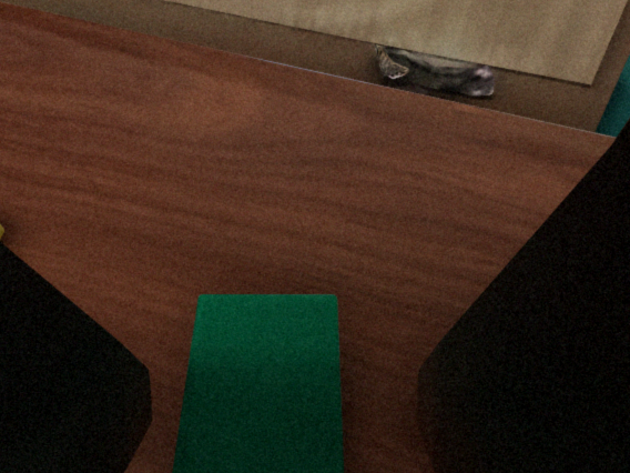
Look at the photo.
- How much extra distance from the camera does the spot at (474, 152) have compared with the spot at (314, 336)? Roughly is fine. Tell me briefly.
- 3 in.
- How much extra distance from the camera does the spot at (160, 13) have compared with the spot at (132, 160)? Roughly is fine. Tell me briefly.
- 3 in.
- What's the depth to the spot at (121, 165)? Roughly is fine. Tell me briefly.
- It's 6 in away.
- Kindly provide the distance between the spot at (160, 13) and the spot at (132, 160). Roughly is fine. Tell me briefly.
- Somewhere around 5 in.
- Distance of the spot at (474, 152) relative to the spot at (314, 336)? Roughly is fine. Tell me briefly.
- The distance is about 4 in.
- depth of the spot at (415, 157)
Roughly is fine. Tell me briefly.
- Estimated at 7 in.
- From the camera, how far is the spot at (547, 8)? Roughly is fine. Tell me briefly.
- 8 in, roughly.
